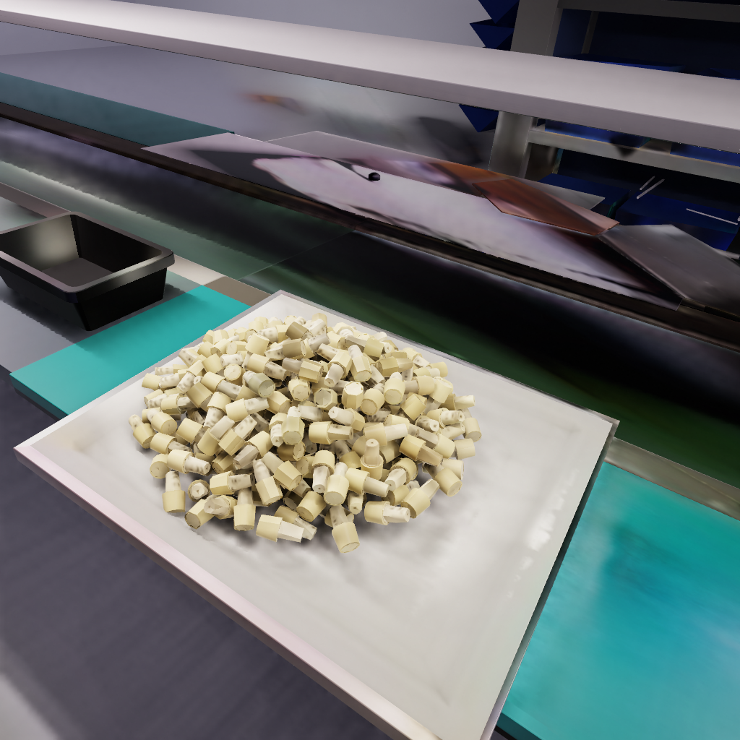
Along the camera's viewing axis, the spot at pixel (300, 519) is 19.6 in out.
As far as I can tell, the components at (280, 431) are 20.1 in from the camera.
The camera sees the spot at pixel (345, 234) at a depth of 46.1 in.
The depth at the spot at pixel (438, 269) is 41.5 in.
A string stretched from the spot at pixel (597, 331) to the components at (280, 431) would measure 24.0 in.
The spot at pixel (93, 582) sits 48.7 in from the camera.
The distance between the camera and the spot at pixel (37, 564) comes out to 49.8 in.
